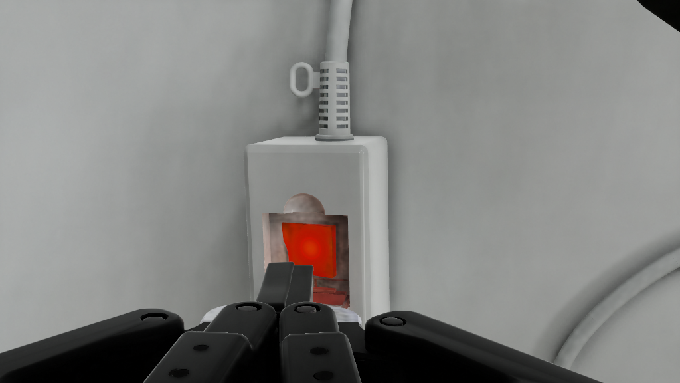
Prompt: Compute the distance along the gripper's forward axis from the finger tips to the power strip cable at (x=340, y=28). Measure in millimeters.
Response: 84 millimeters

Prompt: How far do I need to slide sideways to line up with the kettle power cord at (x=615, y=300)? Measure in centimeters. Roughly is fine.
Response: right by 12 centimeters

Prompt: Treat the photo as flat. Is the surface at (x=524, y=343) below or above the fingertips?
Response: below

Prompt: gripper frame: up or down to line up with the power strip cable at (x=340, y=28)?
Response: up

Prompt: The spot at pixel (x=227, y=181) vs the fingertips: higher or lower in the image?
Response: higher

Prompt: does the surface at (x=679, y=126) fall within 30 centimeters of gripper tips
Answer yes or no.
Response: yes

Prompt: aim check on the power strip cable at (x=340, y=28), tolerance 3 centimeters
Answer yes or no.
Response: no

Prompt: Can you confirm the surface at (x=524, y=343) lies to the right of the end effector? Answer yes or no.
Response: yes

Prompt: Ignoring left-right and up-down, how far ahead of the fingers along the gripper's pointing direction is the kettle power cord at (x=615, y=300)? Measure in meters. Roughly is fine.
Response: 0.07 meters

